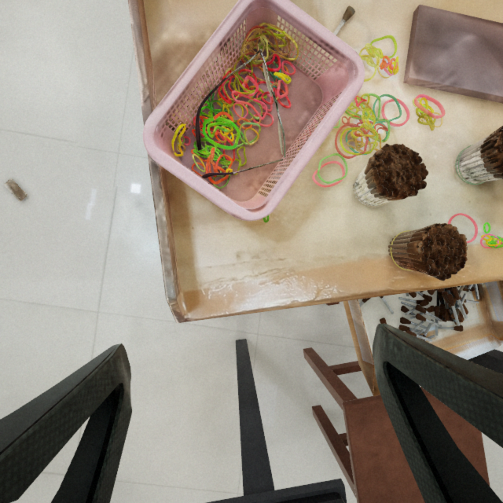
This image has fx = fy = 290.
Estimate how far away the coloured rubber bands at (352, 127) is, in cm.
37.9
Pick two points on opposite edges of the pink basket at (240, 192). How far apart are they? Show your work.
Actual size ≈ 23.2 cm
Edge pixels: (192, 188), (317, 22)
Size in the image = sqrt((317 - 192)^2 + (188 - 22)^2) = 208 px
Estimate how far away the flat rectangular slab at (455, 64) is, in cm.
37.8
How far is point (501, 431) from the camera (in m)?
0.053
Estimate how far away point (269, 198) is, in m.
0.309
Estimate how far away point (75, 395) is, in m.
0.064
